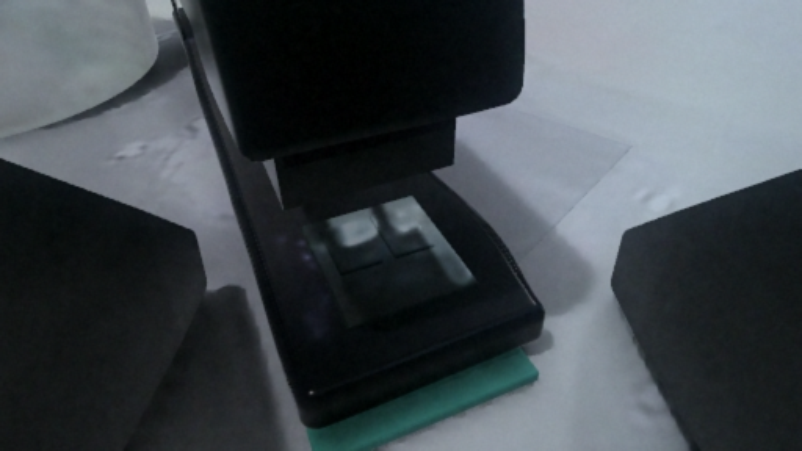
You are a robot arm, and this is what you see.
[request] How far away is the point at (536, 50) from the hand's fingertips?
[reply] 11 cm
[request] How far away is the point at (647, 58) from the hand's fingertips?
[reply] 12 cm
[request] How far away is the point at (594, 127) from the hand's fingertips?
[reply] 7 cm
